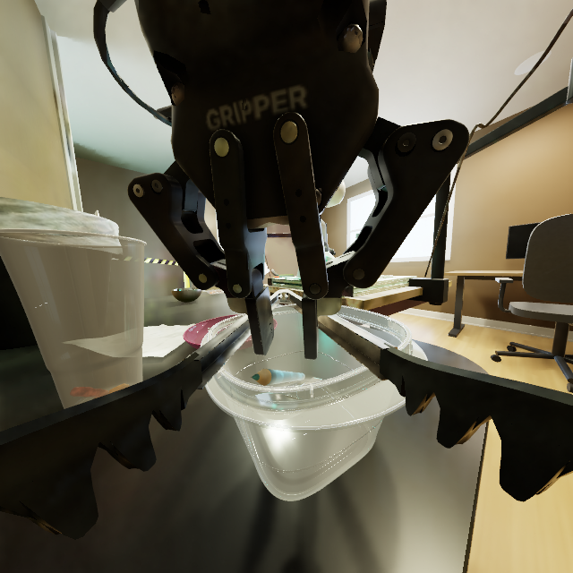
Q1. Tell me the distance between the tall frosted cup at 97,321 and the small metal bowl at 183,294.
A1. Around 63.5 cm.

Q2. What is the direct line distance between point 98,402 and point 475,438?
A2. Around 24.1 cm.

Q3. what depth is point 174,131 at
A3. Around 7.0 cm.

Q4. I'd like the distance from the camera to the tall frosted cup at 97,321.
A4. Around 15.5 cm.

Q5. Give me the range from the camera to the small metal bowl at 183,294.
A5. Around 73.0 cm.

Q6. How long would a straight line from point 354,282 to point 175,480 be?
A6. Around 17.6 cm.

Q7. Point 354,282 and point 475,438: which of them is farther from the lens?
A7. Point 475,438.

